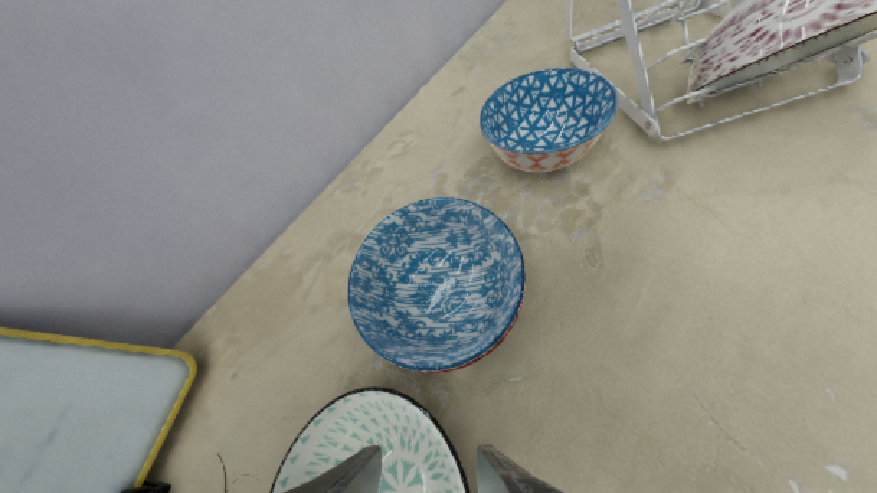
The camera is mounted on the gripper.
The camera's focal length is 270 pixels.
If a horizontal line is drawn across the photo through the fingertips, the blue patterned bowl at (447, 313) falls above it.
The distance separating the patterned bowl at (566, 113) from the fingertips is 31 cm.
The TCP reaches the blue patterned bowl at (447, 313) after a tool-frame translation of 1 cm right, 2 cm down and 12 cm forward.
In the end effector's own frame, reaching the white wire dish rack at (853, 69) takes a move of 35 cm right, 17 cm up and 18 cm forward.
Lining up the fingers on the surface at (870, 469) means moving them 22 cm right and 5 cm down.
